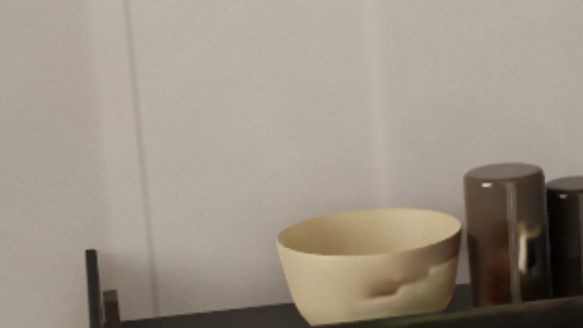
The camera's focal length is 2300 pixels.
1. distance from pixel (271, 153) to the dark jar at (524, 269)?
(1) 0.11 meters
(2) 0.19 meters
2
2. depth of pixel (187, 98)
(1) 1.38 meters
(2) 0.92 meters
1
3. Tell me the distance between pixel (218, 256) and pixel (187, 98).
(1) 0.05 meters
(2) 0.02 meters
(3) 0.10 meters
3
